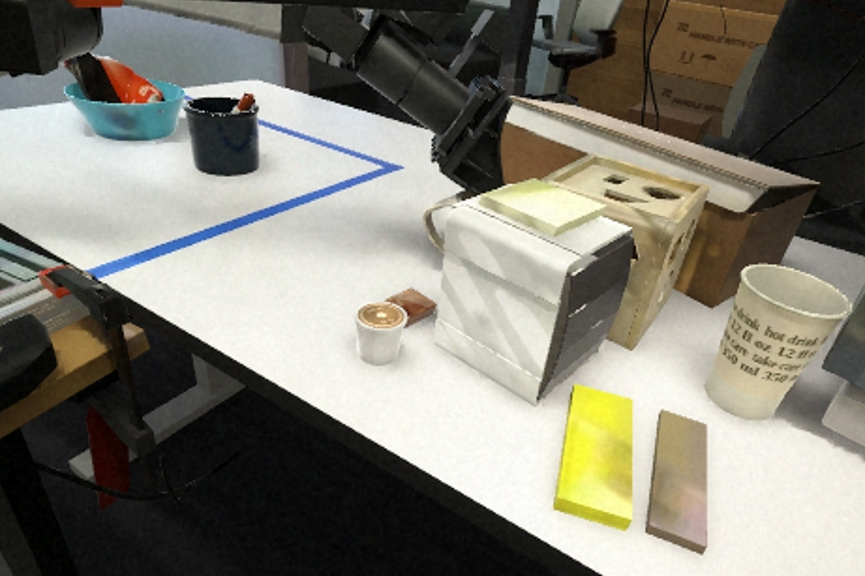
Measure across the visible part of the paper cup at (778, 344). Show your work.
Real span ≈ 13.6 cm
Edge pixels: (754, 420), (802, 272)
Apparent span = sqrt((802 - 754)^2 + (420 - 272)^2) = 156 px
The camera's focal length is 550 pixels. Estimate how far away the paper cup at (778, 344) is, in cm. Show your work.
Distance from the camera = focal length * real span / apparent span = 550 * 13.6 / 156 = 47.9 cm
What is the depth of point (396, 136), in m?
1.10
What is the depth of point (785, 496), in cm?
41.8
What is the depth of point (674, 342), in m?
0.58
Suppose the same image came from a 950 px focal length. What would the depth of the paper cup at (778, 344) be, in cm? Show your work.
Distance from the camera = focal length * real span / apparent span = 950 * 13.6 / 156 = 82.8 cm
